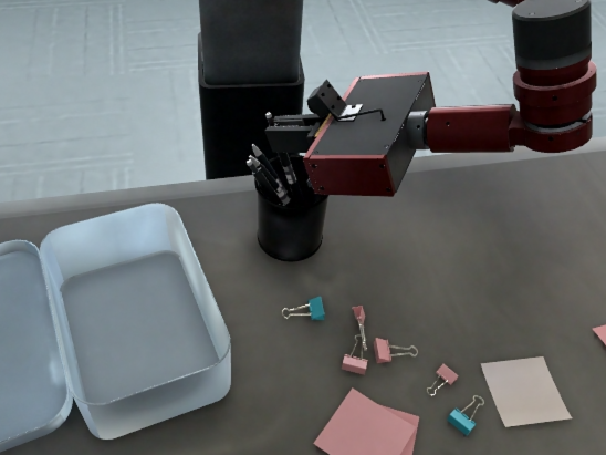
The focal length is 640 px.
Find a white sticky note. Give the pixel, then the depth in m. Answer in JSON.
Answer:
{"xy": [515, 393], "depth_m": 0.675}

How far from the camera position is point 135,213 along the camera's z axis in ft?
2.328

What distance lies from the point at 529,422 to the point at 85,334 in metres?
0.473

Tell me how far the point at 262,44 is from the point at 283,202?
30.2 centimetres

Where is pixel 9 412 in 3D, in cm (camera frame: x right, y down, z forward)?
(-26.2, 16.5, 56.0)

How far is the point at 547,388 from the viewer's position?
682 mm

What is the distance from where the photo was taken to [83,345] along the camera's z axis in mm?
676

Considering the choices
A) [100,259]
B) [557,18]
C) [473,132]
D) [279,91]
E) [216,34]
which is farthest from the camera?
[279,91]

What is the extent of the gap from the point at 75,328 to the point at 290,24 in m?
0.513

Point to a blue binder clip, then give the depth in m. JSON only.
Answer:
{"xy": [463, 421], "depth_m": 0.642}

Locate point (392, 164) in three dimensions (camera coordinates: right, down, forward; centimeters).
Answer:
(8.1, -5.7, 57.9)

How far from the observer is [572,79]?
1.669 ft

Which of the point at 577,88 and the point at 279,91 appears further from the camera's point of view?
the point at 279,91

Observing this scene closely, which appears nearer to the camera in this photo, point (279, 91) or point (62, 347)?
point (62, 347)

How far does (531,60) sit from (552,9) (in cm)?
3.9

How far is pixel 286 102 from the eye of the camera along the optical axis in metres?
1.003

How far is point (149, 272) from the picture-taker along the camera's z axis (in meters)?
0.745

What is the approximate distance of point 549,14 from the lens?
1.587ft

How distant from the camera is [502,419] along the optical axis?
2.145ft
